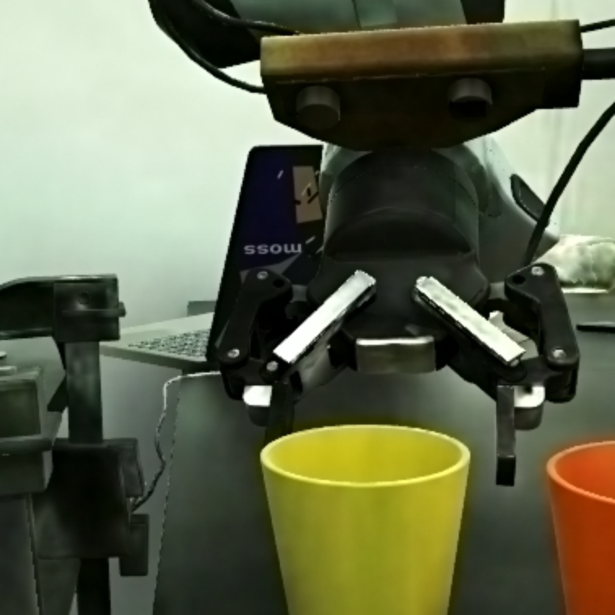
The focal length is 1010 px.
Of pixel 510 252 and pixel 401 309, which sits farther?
pixel 510 252

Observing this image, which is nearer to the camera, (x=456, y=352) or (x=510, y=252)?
(x=456, y=352)

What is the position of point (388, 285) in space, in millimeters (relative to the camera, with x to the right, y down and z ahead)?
(36, -10, 461)

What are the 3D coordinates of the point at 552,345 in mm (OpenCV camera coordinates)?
(101, 16, 422)

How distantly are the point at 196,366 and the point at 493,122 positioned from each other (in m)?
0.517

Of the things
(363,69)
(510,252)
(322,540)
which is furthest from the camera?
(510,252)

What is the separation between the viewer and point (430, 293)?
1.443ft

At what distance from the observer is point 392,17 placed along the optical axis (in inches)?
19.99

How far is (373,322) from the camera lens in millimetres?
447

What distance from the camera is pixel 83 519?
45.8 centimetres

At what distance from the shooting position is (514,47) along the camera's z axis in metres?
0.428

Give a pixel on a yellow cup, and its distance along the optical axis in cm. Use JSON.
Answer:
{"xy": [332, 526], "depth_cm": 34.9}

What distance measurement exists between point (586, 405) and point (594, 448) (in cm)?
40.5

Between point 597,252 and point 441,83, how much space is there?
954 mm

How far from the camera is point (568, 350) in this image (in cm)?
41.9

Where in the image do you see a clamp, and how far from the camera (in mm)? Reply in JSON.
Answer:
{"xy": [85, 529], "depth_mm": 459}

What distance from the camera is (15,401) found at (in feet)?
0.773

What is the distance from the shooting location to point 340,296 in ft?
1.457

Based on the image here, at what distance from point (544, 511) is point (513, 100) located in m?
0.229
